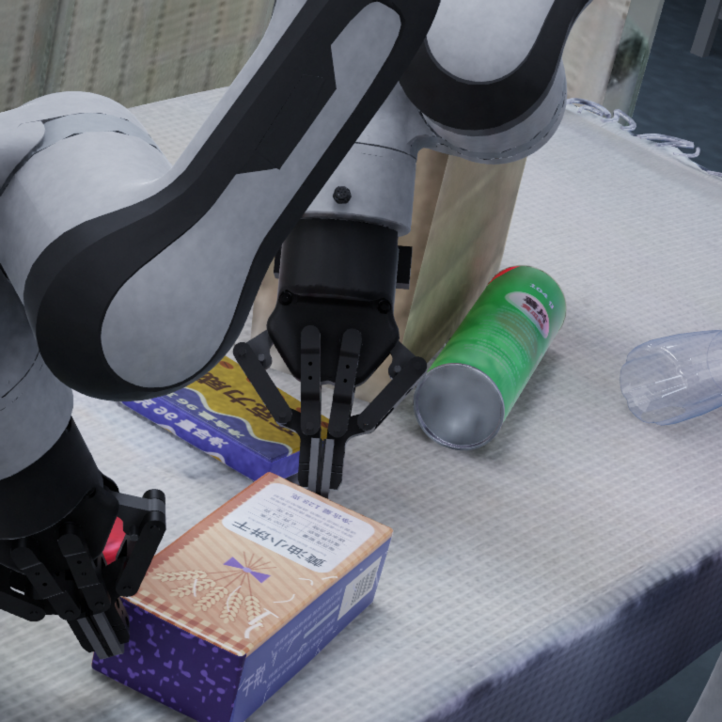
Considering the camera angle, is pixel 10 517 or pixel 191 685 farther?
pixel 191 685

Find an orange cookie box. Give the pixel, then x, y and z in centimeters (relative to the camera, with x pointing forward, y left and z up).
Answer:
(203, 661), at (141.3, 8.7, -16.6)

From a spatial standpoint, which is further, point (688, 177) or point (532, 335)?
point (688, 177)

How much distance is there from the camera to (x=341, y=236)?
159.9cm

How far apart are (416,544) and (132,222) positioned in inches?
22.63

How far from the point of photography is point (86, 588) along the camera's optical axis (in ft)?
4.491

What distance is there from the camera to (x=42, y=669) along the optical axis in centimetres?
144.1

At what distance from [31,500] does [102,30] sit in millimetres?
1270

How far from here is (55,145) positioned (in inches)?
47.56

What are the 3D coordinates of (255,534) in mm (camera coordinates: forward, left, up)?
(1520, 63, -103)

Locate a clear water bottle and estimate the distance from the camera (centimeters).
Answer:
(665, 381), 189.7 centimeters

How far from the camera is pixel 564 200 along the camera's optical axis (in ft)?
7.488

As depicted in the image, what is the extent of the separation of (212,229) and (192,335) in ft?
0.162

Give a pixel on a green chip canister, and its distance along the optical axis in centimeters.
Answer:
(480, 351), 180.2 centimeters

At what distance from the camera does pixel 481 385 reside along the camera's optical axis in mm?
1780

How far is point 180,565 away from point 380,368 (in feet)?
1.277

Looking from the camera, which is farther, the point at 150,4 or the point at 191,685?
the point at 150,4

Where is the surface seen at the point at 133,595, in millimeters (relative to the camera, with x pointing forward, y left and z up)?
(1375, 123, -126)

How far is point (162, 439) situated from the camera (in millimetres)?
1715

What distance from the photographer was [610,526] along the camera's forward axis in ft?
5.750
